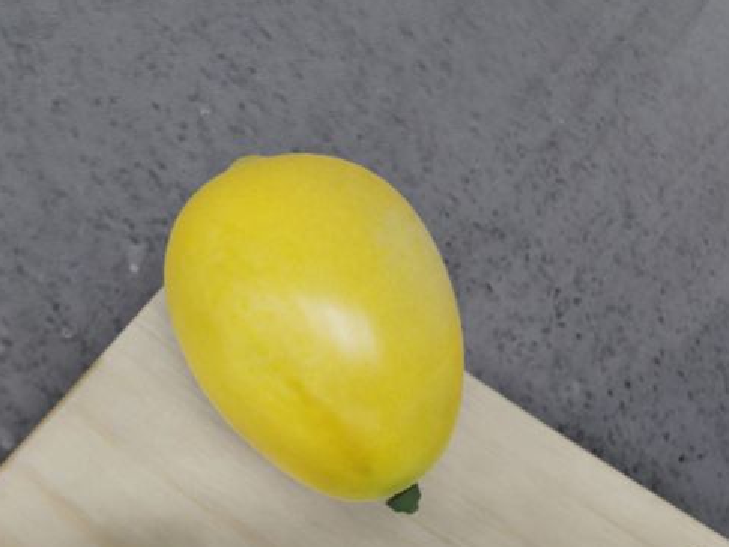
<question>The yellow lemon at (x=358, y=376) and the surface at (x=510, y=9): which of them is farther from the lens? Reply in plain English.</question>
<answer>Farther: the surface at (x=510, y=9)</answer>
<question>What's the distance to the surface at (x=403, y=283) from the camera position (cm)? Roughly is fine. Reply in plain English.</question>
<answer>Roughly 15 centimetres.</answer>
<question>I need the actual distance from the surface at (x=8, y=212) to the surface at (x=705, y=343), not the on-screen one. Answer in cm. Roughly is fine. Reply in plain English.</question>
<answer>My estimate is 27 centimetres.</answer>
<question>What is the distance between the camera and the surface at (x=623, y=466) (cm)? Roughly is fine. Reply in plain English.</question>
<answer>Roughly 24 centimetres from the viewpoint.</answer>
<question>As seen in the photo, which lies farther from the camera: the surface at (x=705, y=343) or the surface at (x=8, y=212)? Reply in plain English.</question>
<answer>The surface at (x=705, y=343), it's more distant.</answer>
<question>Using depth, how far is the surface at (x=510, y=9) from the yellow lemon at (x=358, y=376) (cm)? Roughly is fine. Reply in plain English.</question>
<answer>I'd say 28 centimetres.</answer>
